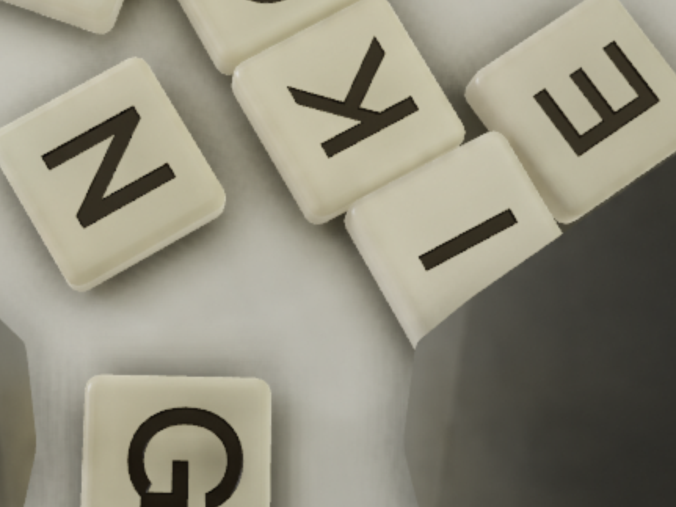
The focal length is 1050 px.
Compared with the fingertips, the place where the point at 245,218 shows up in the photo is higher.
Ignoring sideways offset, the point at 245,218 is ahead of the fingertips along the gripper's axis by 1.0 inches.
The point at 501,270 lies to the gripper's right.
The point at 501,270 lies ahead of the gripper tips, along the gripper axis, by 0.7 inches.
